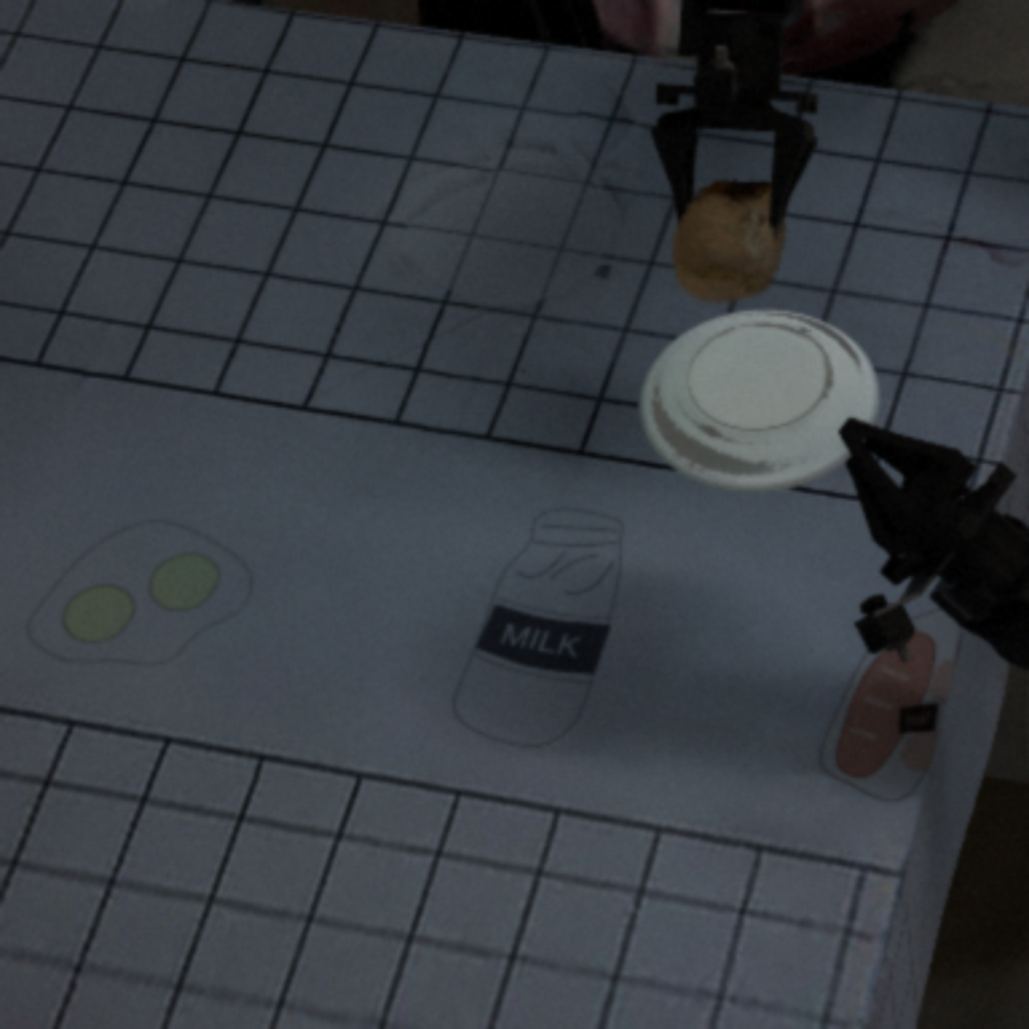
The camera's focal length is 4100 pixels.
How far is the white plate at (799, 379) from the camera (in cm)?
267.1
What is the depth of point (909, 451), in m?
2.647
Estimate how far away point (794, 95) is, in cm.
272.9
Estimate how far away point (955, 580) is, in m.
2.646
